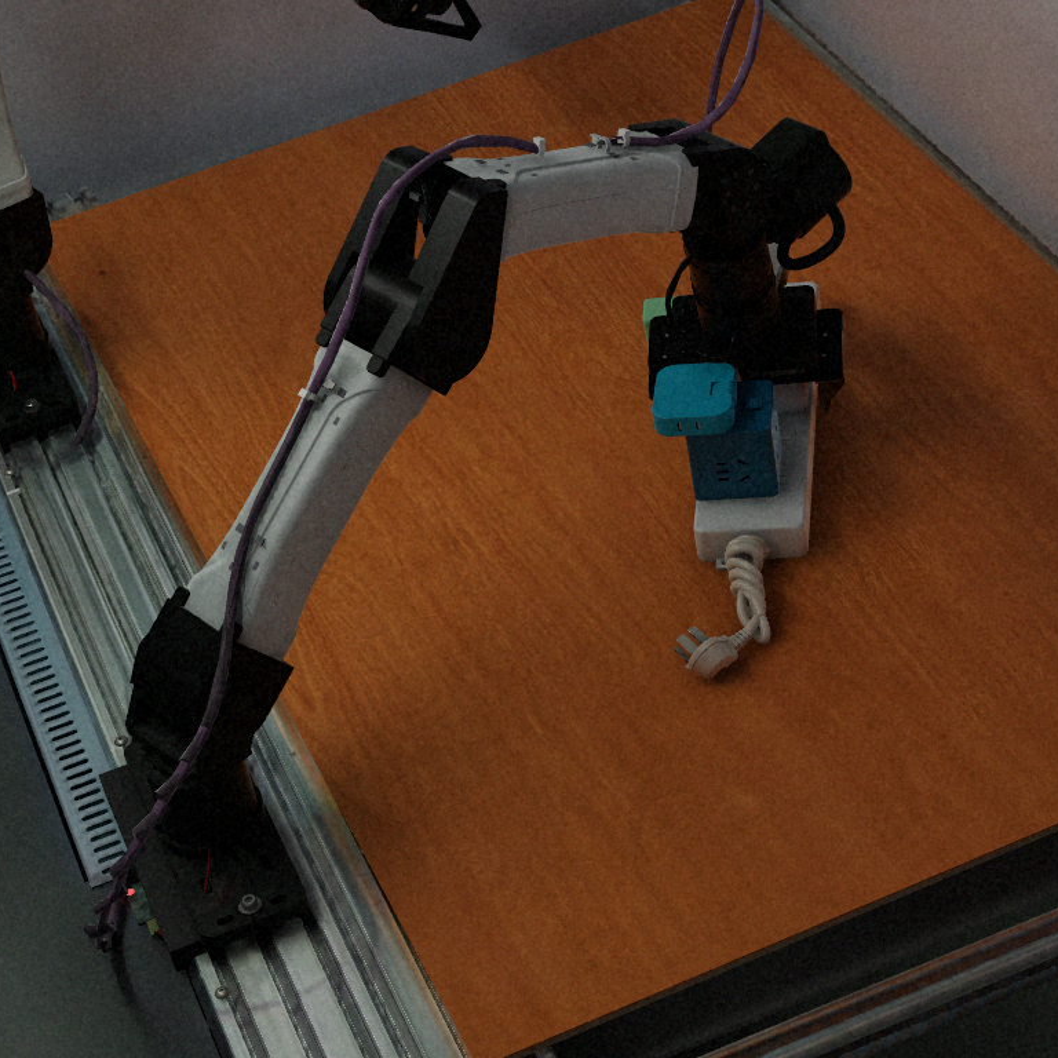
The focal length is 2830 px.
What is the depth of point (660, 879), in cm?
174.9
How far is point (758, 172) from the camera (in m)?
1.88
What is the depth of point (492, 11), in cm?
263.8
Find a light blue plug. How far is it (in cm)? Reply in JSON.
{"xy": [700, 400], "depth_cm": 195.6}
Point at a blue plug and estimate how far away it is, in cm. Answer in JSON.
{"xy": [739, 452], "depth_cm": 195.9}
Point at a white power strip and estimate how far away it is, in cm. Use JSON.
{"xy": [784, 536], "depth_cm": 195.9}
